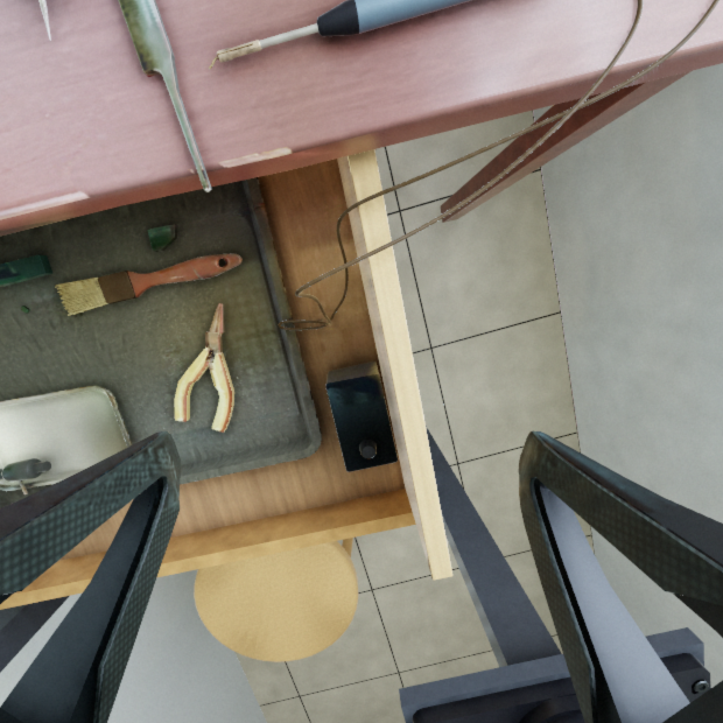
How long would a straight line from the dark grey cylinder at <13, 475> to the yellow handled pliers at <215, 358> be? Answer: approx. 236mm
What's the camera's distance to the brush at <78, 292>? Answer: approx. 341mm
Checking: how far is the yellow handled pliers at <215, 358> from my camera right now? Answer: approx. 357mm
